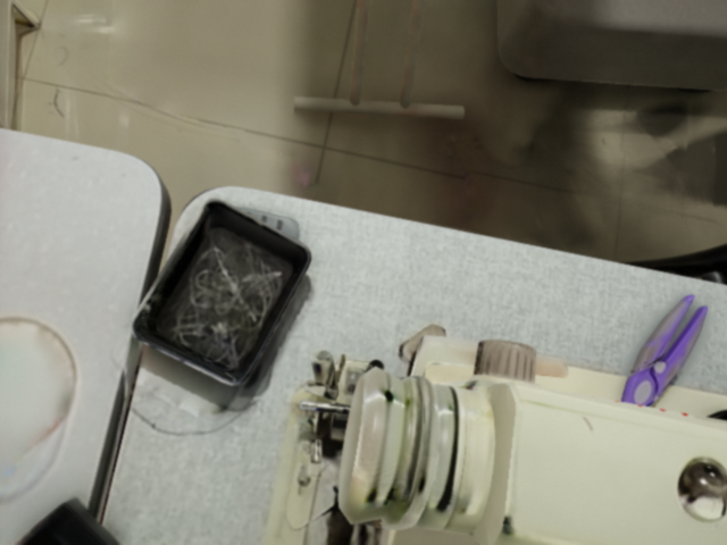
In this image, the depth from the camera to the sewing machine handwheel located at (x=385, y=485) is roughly 0.32 meters.
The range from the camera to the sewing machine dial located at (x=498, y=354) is 0.39 meters.
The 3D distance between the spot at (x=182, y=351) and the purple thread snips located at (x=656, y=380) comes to 0.37 meters.
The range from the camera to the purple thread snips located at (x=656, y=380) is 0.53 meters.
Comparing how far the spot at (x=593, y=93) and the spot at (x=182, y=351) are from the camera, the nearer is the spot at (x=182, y=351).
